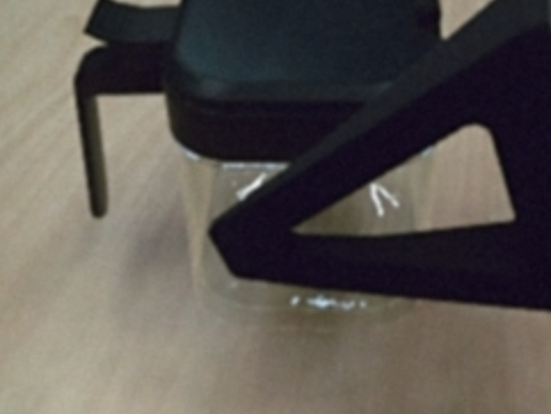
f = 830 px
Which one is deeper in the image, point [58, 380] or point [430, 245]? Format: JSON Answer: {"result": "point [58, 380]"}
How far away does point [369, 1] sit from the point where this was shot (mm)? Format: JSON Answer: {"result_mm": 224}
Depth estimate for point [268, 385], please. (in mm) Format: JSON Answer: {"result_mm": 238}
